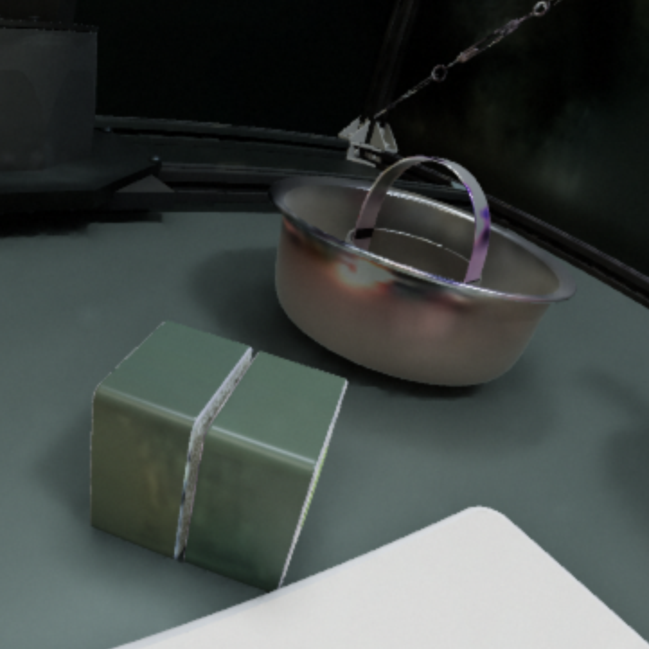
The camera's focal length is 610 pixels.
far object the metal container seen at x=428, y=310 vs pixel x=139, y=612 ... the metal container seen at x=428, y=310
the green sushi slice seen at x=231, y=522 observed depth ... 10.9 cm
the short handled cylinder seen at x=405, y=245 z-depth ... 26.0 cm
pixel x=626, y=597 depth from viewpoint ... 13.8 cm
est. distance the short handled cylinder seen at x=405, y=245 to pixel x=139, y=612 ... 19.3 cm
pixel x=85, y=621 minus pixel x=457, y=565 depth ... -3.2 cm
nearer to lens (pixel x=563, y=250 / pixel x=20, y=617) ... pixel x=20, y=617
